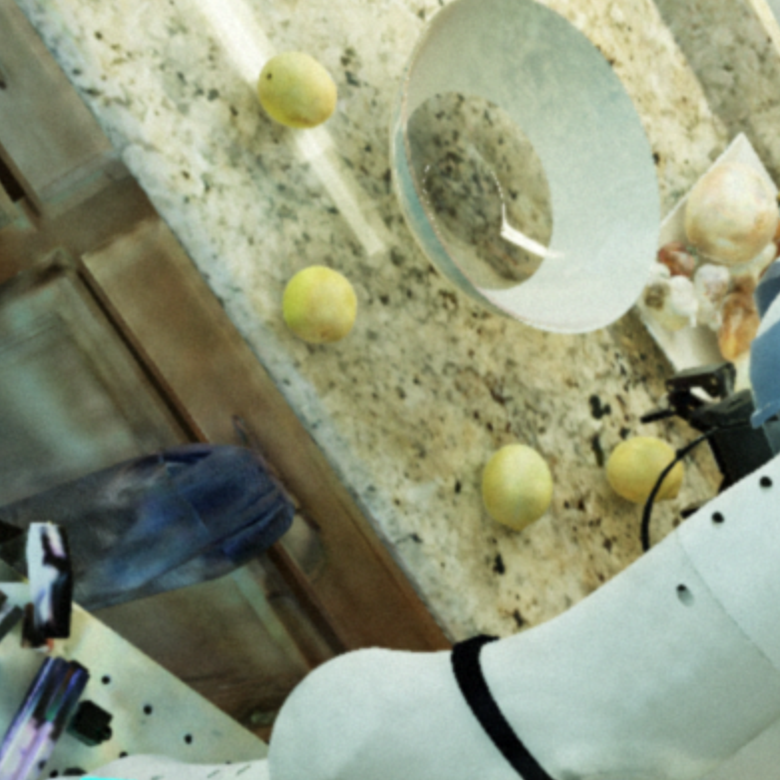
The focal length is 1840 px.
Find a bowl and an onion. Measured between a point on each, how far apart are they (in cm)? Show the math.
Bowl: at (515, 156), depth ≈ 164.6 cm
Onion: at (739, 228), depth ≈ 172.7 cm
Difference across the image ≈ 21.6 cm
Depth difference = 172.7 - 164.6 = 8.1 cm
Distance = sqrt(difference across the image^2 + depth difference^2) = sqrt(21.6^2 + 8.1^2) = 23.1 cm
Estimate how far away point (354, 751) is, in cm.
91.5
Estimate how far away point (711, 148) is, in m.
1.86
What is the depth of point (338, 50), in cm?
154.8
